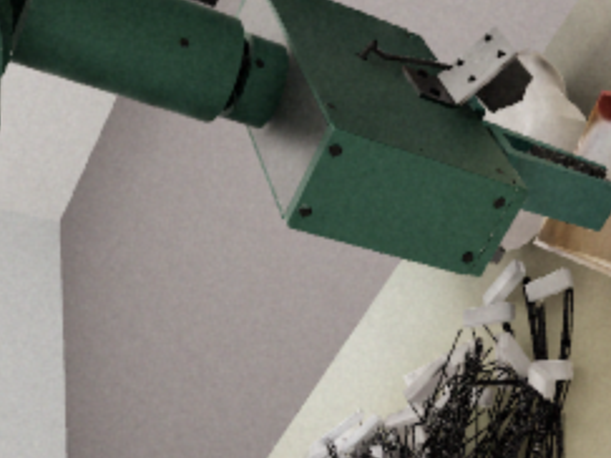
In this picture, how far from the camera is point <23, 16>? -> Roughly 460 millimeters.
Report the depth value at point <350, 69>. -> That's 505 millimeters.
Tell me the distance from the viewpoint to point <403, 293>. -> That's 850 millimeters.
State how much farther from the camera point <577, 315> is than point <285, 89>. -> 170 millimeters.
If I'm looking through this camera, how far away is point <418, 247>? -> 477 millimeters.
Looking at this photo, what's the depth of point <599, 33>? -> Roughly 708 millimeters from the viewpoint.
